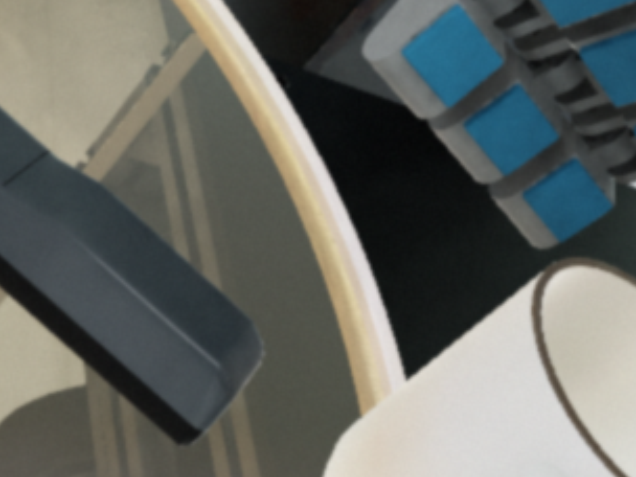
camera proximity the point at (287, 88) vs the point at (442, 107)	the point at (442, 107)
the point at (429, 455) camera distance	0.310 meters
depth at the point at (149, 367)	0.324 meters
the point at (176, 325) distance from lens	0.325 meters
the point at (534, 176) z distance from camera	0.343 meters
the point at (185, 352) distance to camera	0.324 meters
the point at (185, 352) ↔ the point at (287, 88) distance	0.338 meters
